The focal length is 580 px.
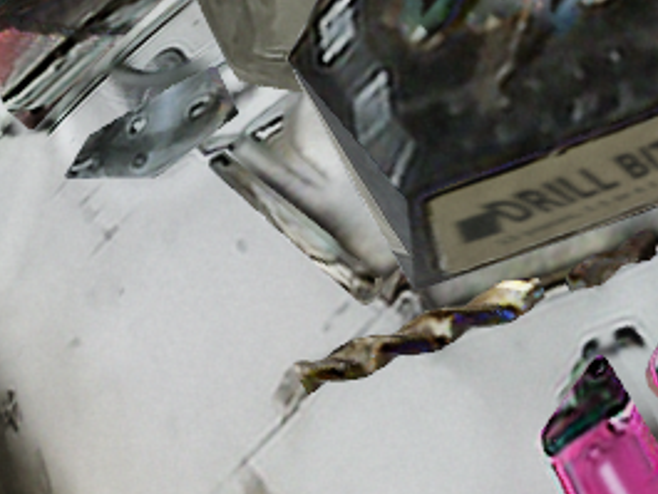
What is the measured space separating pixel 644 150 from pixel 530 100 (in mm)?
29

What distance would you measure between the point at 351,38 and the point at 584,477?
96 millimetres

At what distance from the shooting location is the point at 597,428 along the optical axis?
0.105m

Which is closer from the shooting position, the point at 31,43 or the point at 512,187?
the point at 512,187

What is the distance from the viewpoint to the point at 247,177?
0.155 m

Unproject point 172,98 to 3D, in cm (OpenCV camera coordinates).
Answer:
(-5.0, -4.6, 17.5)

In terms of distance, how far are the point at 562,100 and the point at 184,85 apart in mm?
125

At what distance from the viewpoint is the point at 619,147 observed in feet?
0.310

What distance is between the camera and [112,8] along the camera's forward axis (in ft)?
0.633

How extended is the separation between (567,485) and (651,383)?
30 millimetres

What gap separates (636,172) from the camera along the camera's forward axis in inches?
4.12

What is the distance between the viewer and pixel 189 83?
0.577ft

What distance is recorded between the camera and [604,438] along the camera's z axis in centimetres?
10.4

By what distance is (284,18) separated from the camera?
5.76 inches

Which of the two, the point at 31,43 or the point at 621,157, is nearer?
the point at 621,157

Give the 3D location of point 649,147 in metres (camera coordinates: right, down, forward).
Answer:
(0.061, -0.019, 0.097)
